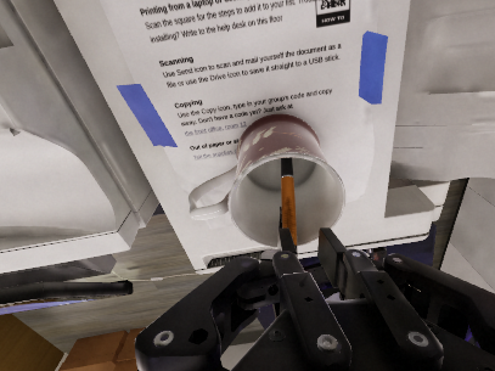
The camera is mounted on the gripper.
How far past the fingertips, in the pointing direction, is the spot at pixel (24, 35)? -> 6.8 centimeters
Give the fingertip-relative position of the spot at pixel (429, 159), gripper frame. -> right 21.7 centimeters, up 3.2 centimeters, forward 18.8 centimeters
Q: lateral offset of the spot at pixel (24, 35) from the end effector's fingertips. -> left 19.6 centimeters
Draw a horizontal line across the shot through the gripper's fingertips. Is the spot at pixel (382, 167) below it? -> no
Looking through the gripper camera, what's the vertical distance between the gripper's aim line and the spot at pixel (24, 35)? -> up 13.9 centimeters
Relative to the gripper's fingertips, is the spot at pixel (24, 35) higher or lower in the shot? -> higher
